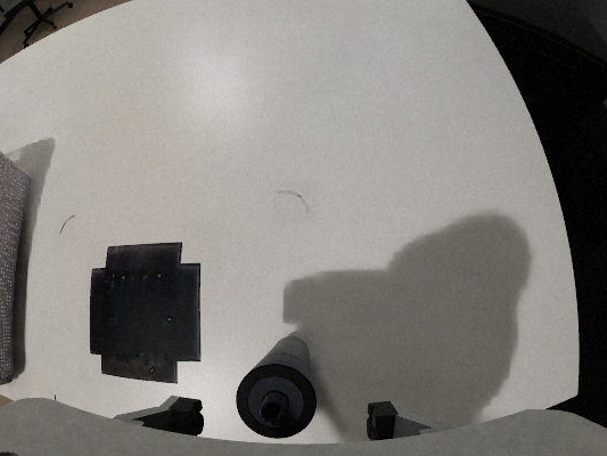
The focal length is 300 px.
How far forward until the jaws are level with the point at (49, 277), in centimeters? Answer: 17.2 centimeters.
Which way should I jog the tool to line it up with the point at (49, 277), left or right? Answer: Left.
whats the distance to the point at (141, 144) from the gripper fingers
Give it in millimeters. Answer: 364 millimeters.
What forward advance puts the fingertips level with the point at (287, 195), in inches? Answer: 7.3 inches.
